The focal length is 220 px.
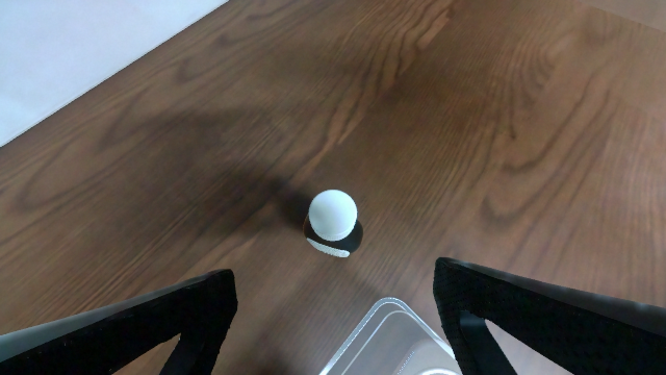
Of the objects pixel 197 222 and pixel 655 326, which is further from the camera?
pixel 197 222

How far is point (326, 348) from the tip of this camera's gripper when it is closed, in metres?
0.178

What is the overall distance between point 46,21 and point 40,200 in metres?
0.214

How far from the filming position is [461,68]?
33.3 centimetres

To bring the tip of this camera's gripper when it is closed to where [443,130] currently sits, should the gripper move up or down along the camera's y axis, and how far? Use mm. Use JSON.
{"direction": "up", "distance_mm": 107}

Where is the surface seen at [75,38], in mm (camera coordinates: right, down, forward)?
(-338, -196, 283)

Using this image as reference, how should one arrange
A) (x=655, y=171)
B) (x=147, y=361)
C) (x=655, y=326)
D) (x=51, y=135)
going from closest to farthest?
(x=655, y=326), (x=147, y=361), (x=655, y=171), (x=51, y=135)

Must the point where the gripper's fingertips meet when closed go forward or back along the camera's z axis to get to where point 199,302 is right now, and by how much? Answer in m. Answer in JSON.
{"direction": "back", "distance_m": 0.017}

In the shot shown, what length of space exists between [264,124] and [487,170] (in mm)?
294

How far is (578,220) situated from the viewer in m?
0.245

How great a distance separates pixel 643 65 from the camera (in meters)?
0.334

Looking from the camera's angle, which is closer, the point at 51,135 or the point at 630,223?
the point at 630,223

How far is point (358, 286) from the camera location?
0.220 m

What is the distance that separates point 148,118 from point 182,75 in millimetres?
85

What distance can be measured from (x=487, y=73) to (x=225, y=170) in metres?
0.405

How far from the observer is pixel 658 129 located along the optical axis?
29.0 cm

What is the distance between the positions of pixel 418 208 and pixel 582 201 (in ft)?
0.633

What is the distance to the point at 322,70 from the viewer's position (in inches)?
13.11

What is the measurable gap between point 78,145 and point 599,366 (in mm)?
456

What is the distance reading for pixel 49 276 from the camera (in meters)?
0.225

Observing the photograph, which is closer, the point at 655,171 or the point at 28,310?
the point at 28,310

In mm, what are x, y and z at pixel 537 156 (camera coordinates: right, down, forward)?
(261, -39, 275)

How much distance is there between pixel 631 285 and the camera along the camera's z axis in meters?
0.220

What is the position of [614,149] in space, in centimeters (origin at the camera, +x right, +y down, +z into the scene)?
(36.4, -4.9, 27.9)

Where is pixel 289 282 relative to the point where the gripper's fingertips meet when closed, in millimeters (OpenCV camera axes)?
(-44, 67, 153)

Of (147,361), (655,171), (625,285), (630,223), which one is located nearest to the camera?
(147,361)

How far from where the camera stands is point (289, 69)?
1.096 ft
